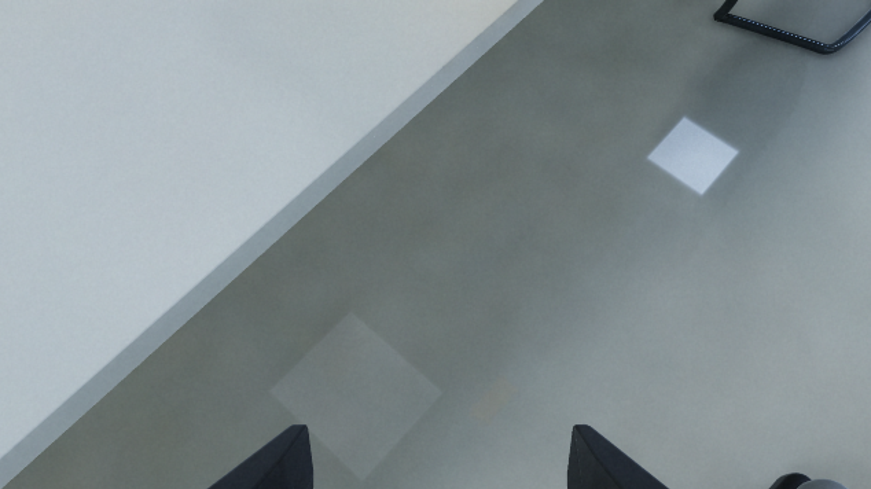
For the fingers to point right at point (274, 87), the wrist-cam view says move up.
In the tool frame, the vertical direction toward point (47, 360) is down.
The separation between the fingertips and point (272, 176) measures 31.8 centimeters.
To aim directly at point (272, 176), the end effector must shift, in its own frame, down.
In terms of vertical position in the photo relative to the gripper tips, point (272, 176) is further up.
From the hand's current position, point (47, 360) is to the left.
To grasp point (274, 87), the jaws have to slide left.
